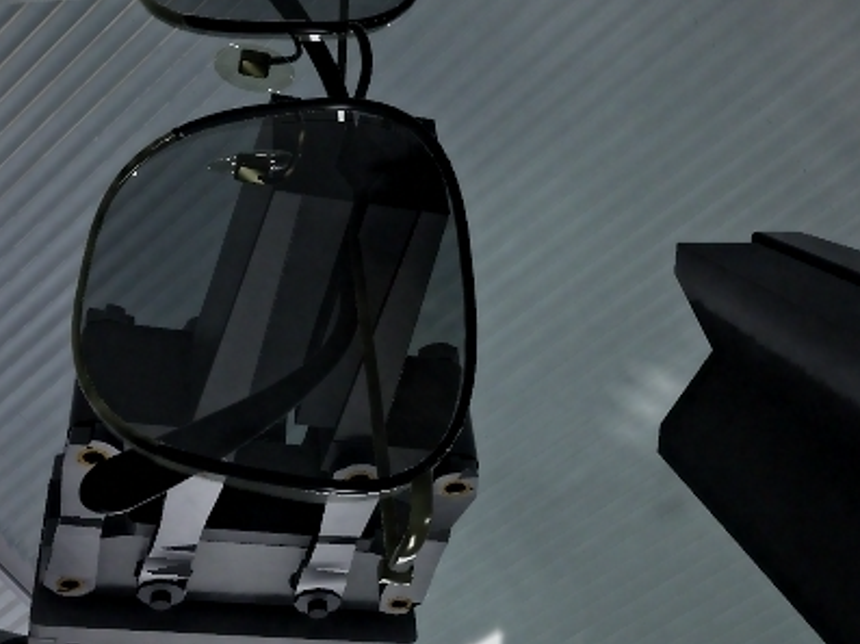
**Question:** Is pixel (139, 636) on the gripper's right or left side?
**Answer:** Left

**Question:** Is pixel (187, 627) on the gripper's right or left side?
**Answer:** Left

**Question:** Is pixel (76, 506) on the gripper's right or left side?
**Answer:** Left

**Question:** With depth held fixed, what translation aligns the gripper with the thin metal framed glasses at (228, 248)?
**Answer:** 1 centimetre to the left, then 0 centimetres up

